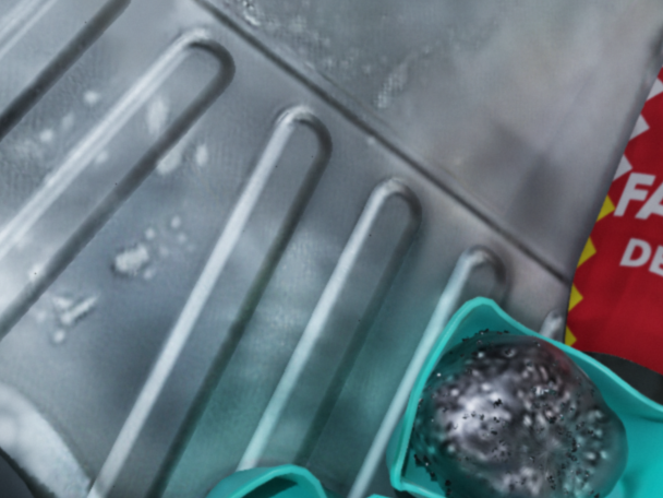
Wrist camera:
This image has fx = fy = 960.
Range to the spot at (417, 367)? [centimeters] 39.5 cm or so.
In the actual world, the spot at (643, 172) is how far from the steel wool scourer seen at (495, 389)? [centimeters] Roughly 12.4 cm in a straight line.
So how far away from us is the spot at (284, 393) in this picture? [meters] I'd estimate 0.377 m.
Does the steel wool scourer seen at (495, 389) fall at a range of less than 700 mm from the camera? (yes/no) Yes.
